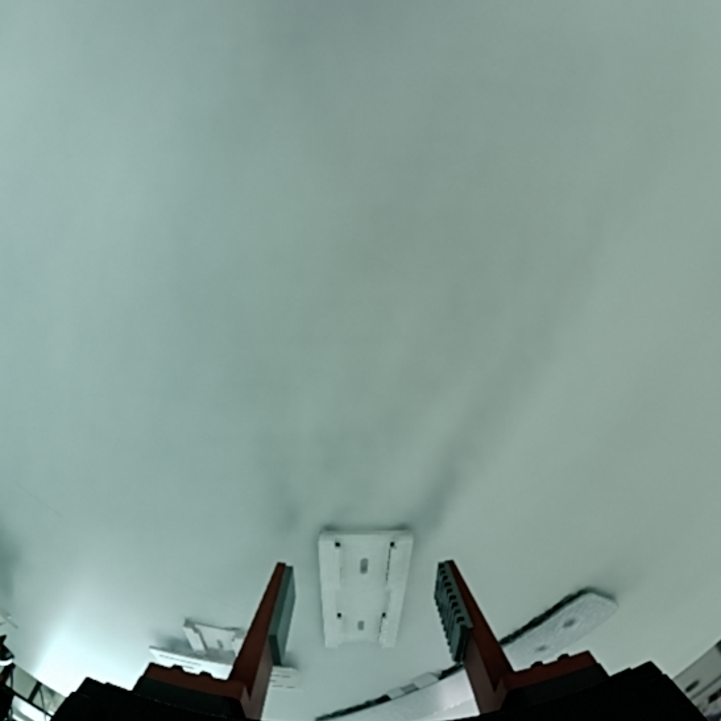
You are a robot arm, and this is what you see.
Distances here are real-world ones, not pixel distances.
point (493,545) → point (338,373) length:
0.120 m
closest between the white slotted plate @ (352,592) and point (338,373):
Point (338,373)
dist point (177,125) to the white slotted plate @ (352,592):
0.218 m
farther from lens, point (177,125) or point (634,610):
Point (634,610)
